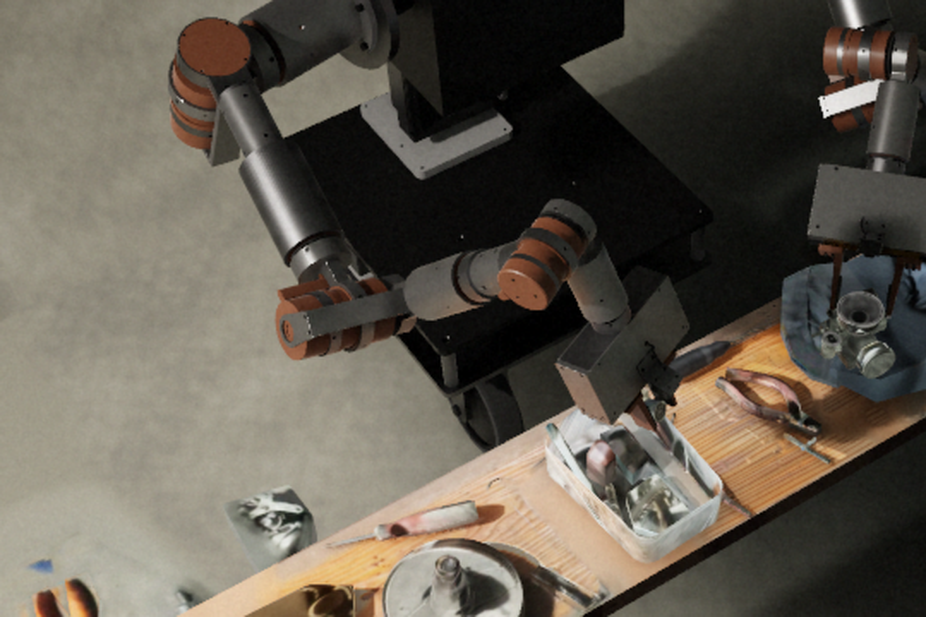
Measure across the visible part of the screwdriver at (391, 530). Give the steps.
True size ≈ 17.7 cm
Edge pixels: (320, 548), (476, 509)
Apparent size = √((476 - 320)² + (548 - 509)²) = 161 px
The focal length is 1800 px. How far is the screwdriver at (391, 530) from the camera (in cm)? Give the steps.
Distance = focal length · true size / apparent size = 1800 · 17.7 / 161 = 197.9 cm
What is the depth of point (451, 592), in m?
1.870
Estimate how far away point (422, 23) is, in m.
2.242
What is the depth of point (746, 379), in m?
2.117
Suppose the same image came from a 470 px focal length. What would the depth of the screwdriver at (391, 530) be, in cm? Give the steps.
Distance = focal length · true size / apparent size = 470 · 17.7 / 161 = 51.7 cm
